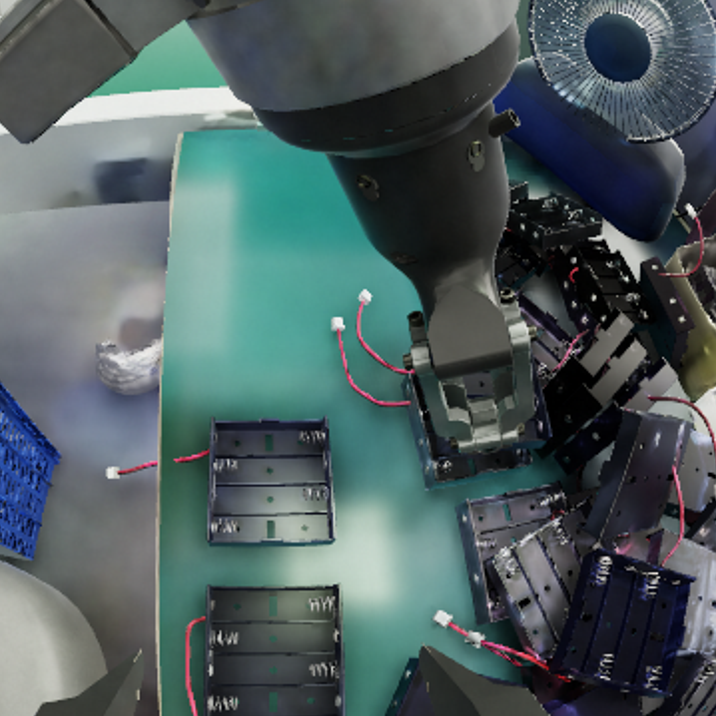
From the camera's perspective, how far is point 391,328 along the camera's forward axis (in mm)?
301

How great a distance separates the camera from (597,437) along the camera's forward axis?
234mm

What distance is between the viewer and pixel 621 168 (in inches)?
14.95

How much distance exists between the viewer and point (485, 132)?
0.356 feet

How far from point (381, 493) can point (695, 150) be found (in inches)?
19.35

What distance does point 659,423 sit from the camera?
0.198 meters

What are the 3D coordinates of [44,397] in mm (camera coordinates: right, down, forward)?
(-711, 105, 950)

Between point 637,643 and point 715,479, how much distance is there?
0.455 ft

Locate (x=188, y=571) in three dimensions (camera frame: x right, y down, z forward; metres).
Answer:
(-0.074, 0.101, 0.201)

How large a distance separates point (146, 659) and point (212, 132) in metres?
0.867

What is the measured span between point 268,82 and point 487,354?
3.71 inches

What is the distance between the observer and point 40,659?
465 mm

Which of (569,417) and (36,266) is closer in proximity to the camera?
(569,417)

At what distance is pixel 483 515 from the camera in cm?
24.2

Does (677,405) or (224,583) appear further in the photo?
(677,405)

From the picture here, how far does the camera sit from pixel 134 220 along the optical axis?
1.309 metres

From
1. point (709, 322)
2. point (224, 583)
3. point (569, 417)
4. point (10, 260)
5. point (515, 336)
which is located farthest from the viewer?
point (10, 260)
